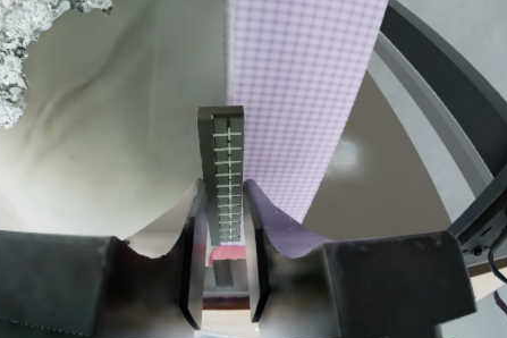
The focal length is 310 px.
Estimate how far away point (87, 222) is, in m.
0.185
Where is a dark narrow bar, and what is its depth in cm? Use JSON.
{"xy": [211, 124], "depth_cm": 11.1}
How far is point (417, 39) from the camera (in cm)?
29.8
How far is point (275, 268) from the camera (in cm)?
6.9
